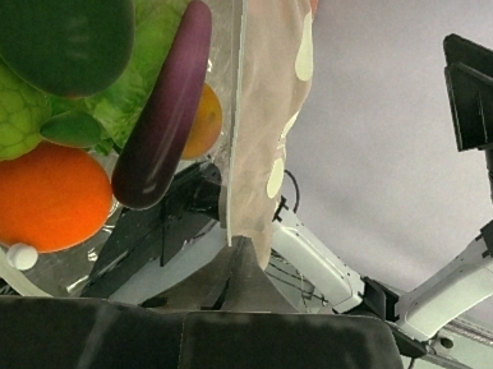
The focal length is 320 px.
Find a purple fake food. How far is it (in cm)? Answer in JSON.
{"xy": [174, 123], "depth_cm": 22.8}
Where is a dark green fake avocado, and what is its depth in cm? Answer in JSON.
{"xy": [37, 27], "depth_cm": 13.4}
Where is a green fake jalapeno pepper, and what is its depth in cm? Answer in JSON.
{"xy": [78, 125], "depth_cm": 18.8}
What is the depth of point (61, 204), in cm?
19.2
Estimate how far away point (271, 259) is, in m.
1.092
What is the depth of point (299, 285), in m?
1.100
